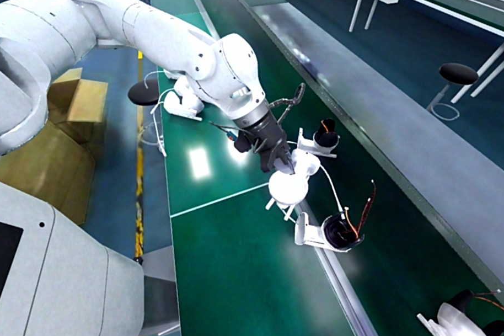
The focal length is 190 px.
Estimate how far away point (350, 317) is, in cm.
45.7
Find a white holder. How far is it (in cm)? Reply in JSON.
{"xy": [284, 185], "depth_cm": 45.9}
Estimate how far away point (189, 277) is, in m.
0.497
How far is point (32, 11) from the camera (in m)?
0.275
